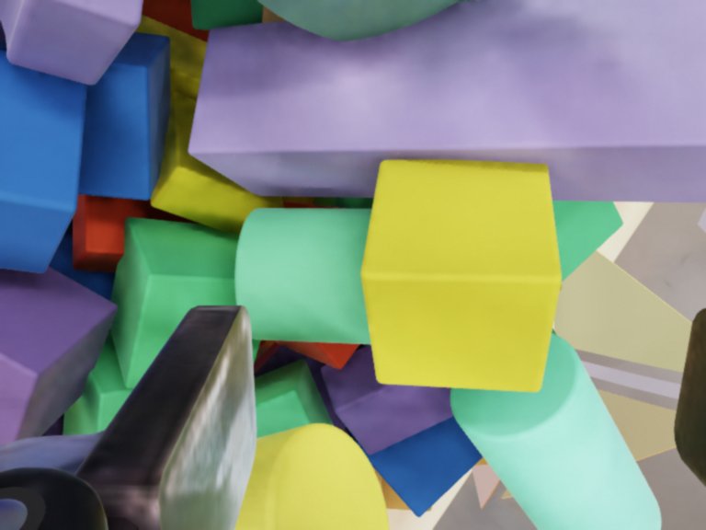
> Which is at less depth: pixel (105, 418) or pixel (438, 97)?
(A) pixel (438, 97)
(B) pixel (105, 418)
A
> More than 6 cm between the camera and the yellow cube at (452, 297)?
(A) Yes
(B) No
A
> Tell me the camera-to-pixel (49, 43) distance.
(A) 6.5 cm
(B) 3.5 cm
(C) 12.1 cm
C
